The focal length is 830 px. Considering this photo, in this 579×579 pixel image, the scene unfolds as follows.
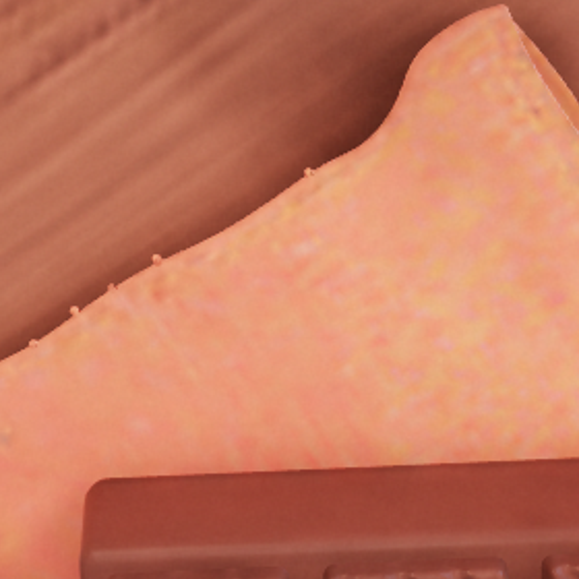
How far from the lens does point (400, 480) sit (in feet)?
0.29

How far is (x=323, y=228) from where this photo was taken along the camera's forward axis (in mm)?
88

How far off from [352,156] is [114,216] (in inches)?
1.18

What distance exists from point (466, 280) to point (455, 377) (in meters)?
0.01

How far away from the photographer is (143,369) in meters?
0.09

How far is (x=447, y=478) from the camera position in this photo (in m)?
0.09

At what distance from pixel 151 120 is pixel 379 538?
5.2cm

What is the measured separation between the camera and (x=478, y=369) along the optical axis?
0.09m

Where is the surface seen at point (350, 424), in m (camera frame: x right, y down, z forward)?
(0.007, 0.014, 0.091)

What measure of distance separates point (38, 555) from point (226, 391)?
0.03 metres

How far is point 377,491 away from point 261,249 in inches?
1.09

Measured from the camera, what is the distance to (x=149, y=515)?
86 millimetres

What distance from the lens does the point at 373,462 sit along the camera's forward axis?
3.59 inches

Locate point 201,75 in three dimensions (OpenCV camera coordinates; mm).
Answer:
(-10, -25, 96)

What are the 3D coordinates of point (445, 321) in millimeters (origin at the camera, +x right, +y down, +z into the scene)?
(17, 3, 89)

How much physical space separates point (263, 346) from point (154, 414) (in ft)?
0.05

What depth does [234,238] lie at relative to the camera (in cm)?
8.9

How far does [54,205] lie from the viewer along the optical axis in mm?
99
